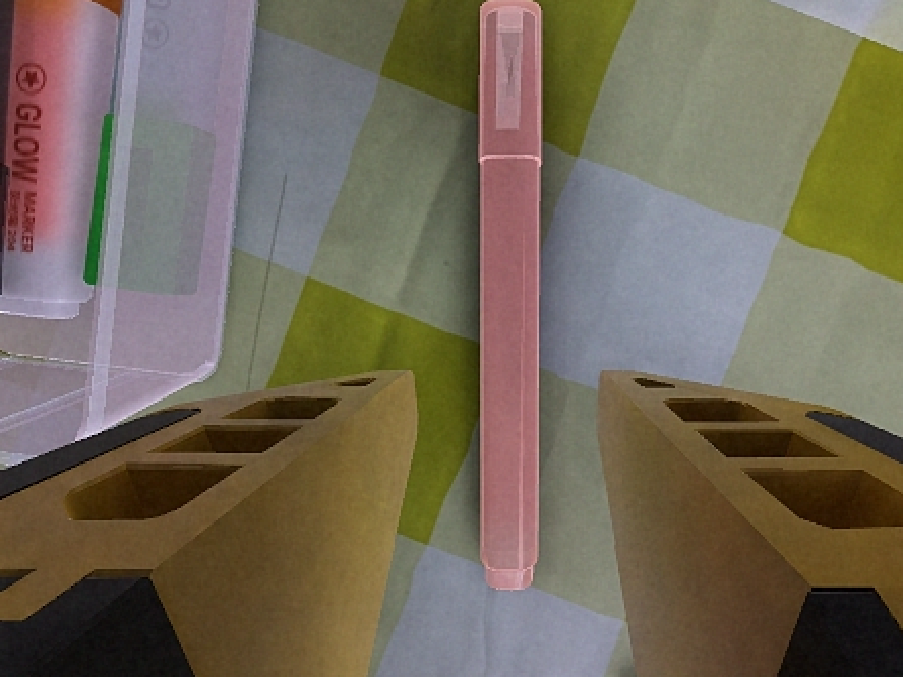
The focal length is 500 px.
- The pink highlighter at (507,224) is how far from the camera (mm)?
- It's about 113mm away.
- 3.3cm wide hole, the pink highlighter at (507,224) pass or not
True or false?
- true
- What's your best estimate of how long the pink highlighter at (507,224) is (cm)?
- Approximately 10.1cm.
